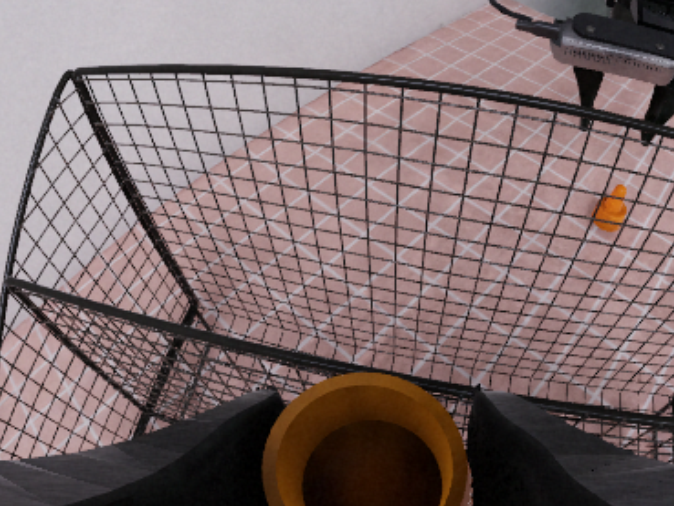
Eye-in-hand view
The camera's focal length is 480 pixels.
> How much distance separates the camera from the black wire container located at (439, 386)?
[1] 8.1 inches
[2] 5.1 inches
2
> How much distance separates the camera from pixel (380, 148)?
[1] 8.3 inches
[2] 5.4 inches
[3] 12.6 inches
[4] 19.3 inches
4
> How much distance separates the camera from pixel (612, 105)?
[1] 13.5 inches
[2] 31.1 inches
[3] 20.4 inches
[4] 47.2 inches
3
